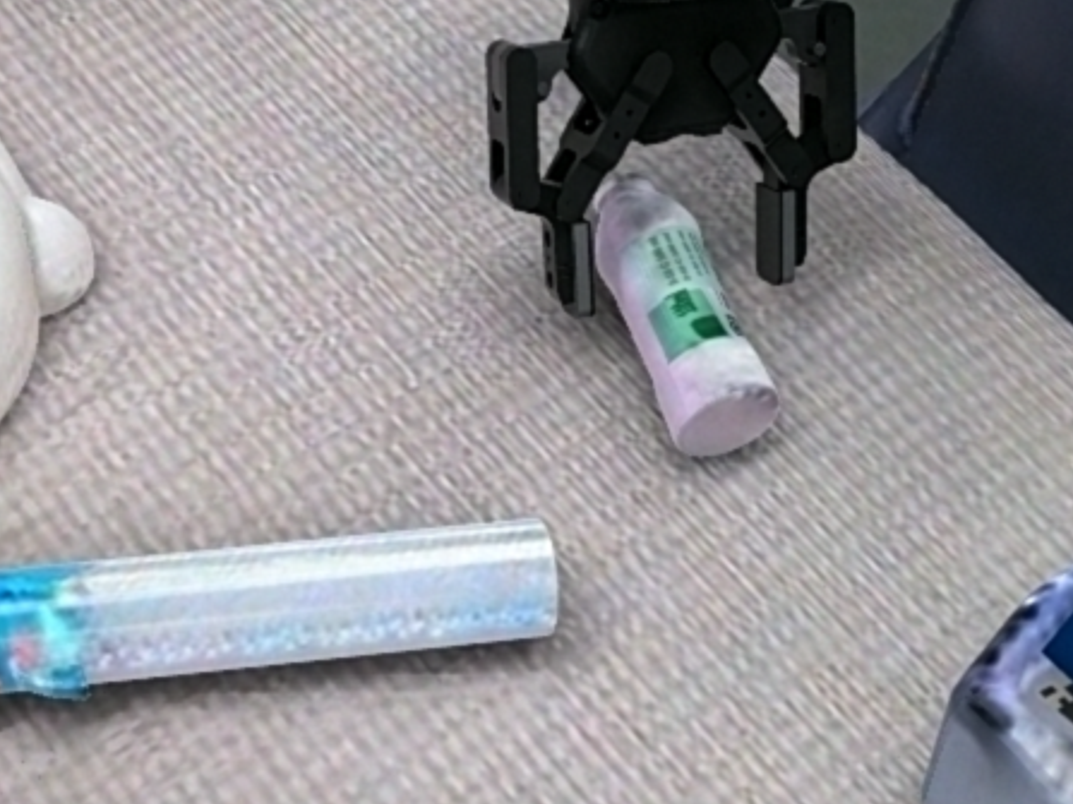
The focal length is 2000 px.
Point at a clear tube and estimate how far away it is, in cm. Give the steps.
Position in the image: (114, 618)
Edges: (100, 560), (113, 681)
Size in the image = √((113 - 100)² + (681 - 560)²) = 122 px
Physical size ≈ 4.2 cm
Depth = focal length × physical size / size in the image = 2000 × 4.2 / 122 = 68.9 cm
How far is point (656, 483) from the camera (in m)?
0.769
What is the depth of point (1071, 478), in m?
0.783
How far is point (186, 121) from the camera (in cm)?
84.8
